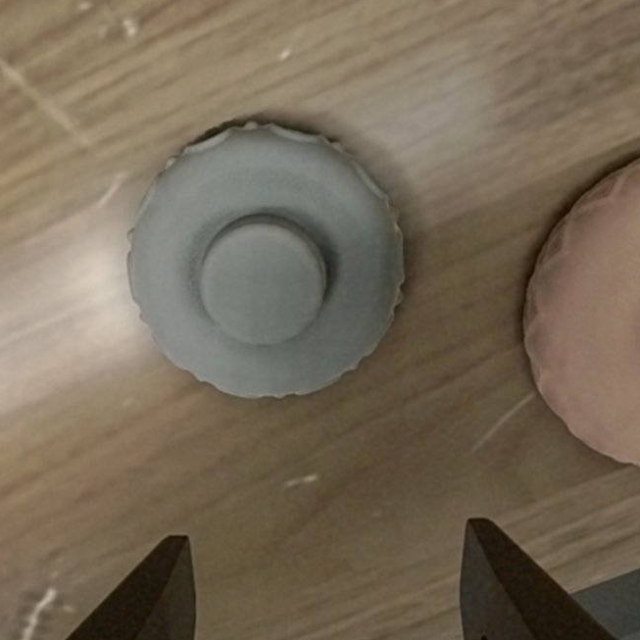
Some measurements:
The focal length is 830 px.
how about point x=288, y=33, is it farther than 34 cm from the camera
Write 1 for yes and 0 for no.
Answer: 0
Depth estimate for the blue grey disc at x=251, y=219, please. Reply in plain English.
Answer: Seen from the camera, the blue grey disc at x=251, y=219 lies at a depth of 17 cm.
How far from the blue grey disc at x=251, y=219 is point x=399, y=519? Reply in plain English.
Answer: The vector from point x=399, y=519 to the blue grey disc at x=251, y=219 has a length of 9 cm.
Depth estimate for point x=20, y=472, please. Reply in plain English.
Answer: From the lens, point x=20, y=472 is about 21 cm away.
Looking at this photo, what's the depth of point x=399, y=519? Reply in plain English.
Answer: In camera coordinates, point x=399, y=519 has a depth of 21 cm.
